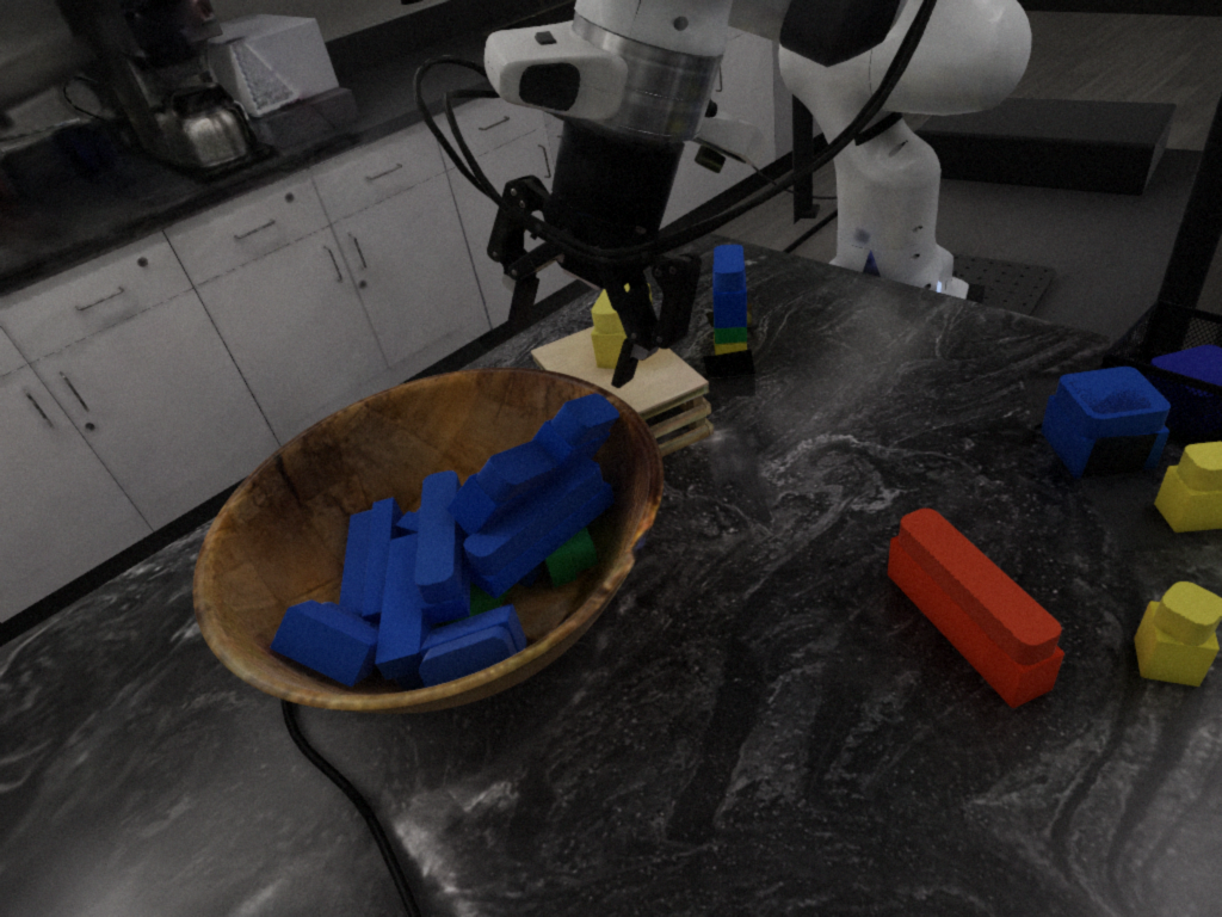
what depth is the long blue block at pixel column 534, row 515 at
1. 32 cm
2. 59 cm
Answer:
2.
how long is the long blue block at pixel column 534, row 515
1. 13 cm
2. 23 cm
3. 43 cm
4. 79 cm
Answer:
1.
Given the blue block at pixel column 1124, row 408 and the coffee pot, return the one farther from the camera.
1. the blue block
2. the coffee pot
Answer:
2.
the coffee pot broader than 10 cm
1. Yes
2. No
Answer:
1.
